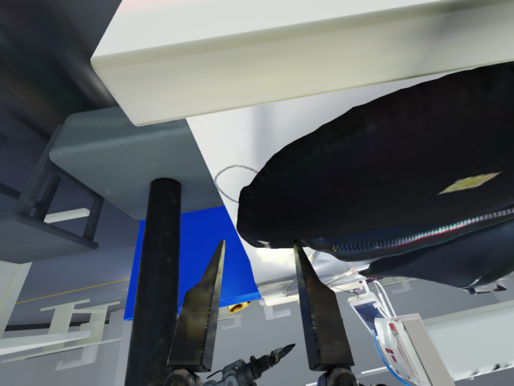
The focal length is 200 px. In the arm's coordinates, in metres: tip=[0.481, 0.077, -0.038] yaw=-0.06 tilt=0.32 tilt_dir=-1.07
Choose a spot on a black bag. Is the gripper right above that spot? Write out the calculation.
Black bag: pixel (381, 247)
Going straight down, the gripper lands at: (255, 222)
Offset right in the picture ≈ 0.109 m
Offset up in the picture ≈ -0.055 m
Picture right, in the arm's axes = (cos(yaw), sin(yaw)) = (cos(-0.06), sin(-0.06)) = (0.998, -0.060)
Picture up, in the arm's axes = (-sin(yaw), cos(yaw)) = (0.060, 0.998)
Move = offset right × picture right + offset up × picture up = 0.109 × (0.998, -0.060) + (-0.055) × (0.060, 0.998) = (0.105, -0.061) m
New position = tip + move = (0.481, 0.077) + (0.105, -0.061) = (0.586, 0.016) m
Distance to move = √(0.105² + (-0.061)²) = 0.121 m
Lined up (within 0.02 m)? 0.121 ≥ 0.02, so no
